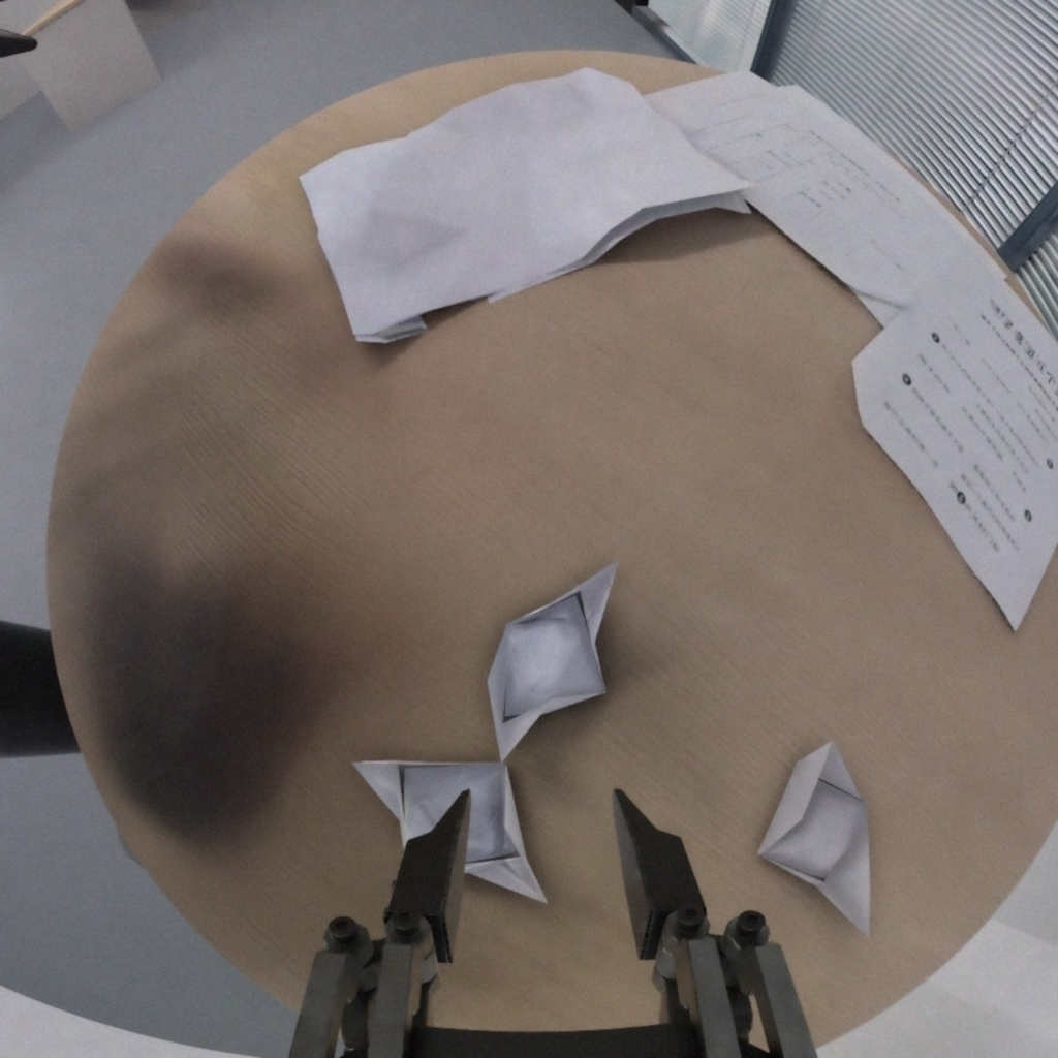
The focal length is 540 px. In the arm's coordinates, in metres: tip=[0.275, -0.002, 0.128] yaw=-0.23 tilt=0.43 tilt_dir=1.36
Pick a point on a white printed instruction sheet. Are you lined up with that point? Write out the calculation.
White printed instruction sheet: at (974, 375)
Spot straight below the gripper: (539, 756)
Error right in the picture ~ 0.323 m
Error up in the picture ~ 0.226 m
Picture right, in the arm's axes = (cos(yaw), sin(yaw)) = (cos(-0.23), sin(-0.23)) = (0.974, -0.228)
Picture up, in the arm's axes = (-sin(yaw), cos(yaw)) = (0.228, 0.974)
Move = error right * picture right + error up * picture up = 0.323 * (0.974, -0.228) + 0.226 * (0.228, 0.974) = (0.366, 0.146) m
Target = tip + move = (0.275, -0.002) + (0.366, 0.146) = (0.641, 0.144) m
Length of the move = sqrt(0.366**2 + 0.146**2) = 0.394 m
Lined up (within 0.02 m)? 0.394 >= 0.02, so no
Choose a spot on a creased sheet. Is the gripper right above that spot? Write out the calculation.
Creased sheet: at (551, 172)
Spot straight below the gripper: (539, 756)
Error right in the picture ~ 0.011 m
Error up in the picture ~ 0.374 m
Picture right, in the arm's axes = (cos(yaw), sin(yaw)) = (cos(-0.23), sin(-0.23)) = (0.974, -0.228)
Picture up, in the arm's axes = (-sin(yaw), cos(yaw)) = (0.228, 0.974)
Move = error right * picture right + error up * picture up = 0.011 * (0.974, -0.228) + 0.374 * (0.228, 0.974) = (0.096, 0.362) m
Target = tip + move = (0.275, -0.002) + (0.096, 0.362) = (0.371, 0.360) m
Length of the move = sqrt(0.096**2 + 0.362**2) = 0.375 m
Lined up (within 0.02 m)? 0.375 >= 0.02, so no
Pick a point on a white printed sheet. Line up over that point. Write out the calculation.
White printed sheet: at (814, 197)
Spot straight below the gripper: (539, 756)
Error right in the picture ~ 0.221 m
Error up in the picture ~ 0.379 m
Picture right, in the arm's axes = (cos(yaw), sin(yaw)) = (cos(-0.23), sin(-0.23)) = (0.974, -0.228)
Picture up, in the arm's axes = (-sin(yaw), cos(yaw)) = (0.228, 0.974)
Move = error right * picture right + error up * picture up = 0.221 * (0.974, -0.228) + 0.379 * (0.228, 0.974) = (0.302, 0.319) m
Target = tip + move = (0.275, -0.002) + (0.302, 0.319) = (0.577, 0.317) m
Length of the move = sqrt(0.302**2 + 0.319**2) = 0.439 m
Lined up already (within 0.02 m)? 0.439 >= 0.02, so no
